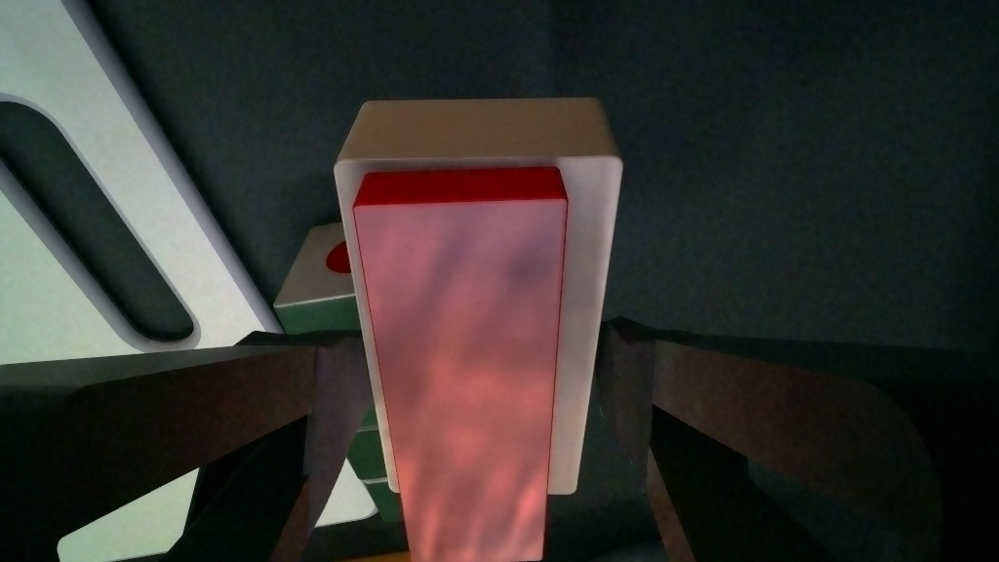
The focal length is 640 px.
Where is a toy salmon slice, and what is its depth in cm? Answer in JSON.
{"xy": [464, 454], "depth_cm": 9.9}
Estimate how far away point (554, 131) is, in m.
0.089
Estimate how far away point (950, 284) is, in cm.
19.2
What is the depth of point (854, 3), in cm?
14.5
